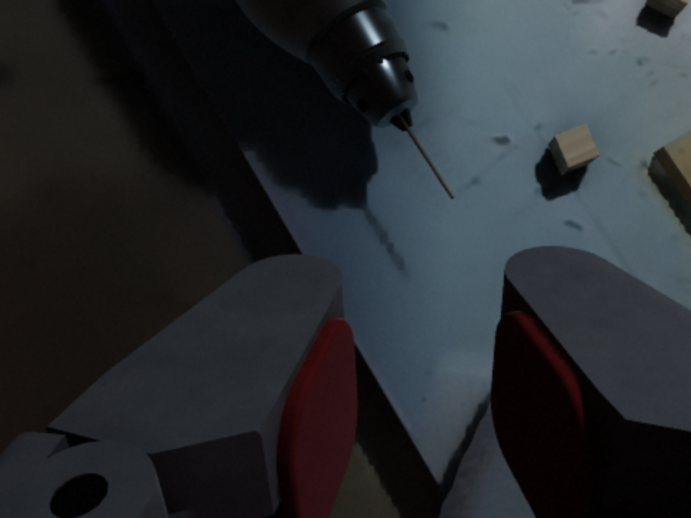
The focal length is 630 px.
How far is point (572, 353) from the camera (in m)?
0.089
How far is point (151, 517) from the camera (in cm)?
6.8
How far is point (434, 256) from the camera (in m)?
0.194
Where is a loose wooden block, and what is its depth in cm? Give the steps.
Location: (576, 144)
Opposite edges: (553, 157), (592, 141)
Size in pixels = √((592 - 553)² + (157 - 141)²) = 42 px
Real size ≈ 1.2 cm
Depth = focal length · real size / size in pixels = 630 · 1.2 / 42 = 18.0 cm
